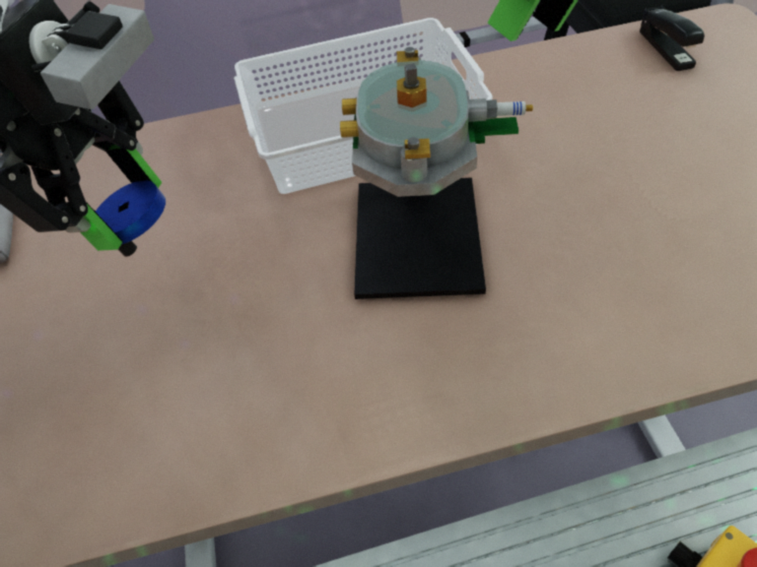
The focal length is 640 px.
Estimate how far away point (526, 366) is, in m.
0.62
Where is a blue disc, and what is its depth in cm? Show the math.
Location: (116, 211)
Endpoints: (114, 231), (157, 188)
Size in pixels = sqrt((157 - 114)^2 + (231 - 188)^2) = 61 px
Physical size: about 5.0 cm
Depth = focal length * physical size / size in pixels = 640 * 5.0 / 61 = 52.5 cm
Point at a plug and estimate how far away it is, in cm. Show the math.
Location: (520, 106)
Endpoints: (486, 109), (533, 109)
Size in pixels = 533 - 486 = 47 px
Physical size: about 4.3 cm
Depth = focal length * physical size / size in pixels = 640 * 4.3 / 47 = 58.6 cm
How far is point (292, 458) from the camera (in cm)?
58.2
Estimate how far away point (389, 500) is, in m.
1.34
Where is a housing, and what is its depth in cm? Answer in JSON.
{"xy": [446, 148], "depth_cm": 55.4}
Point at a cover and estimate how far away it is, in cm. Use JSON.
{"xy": [398, 110], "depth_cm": 56.7}
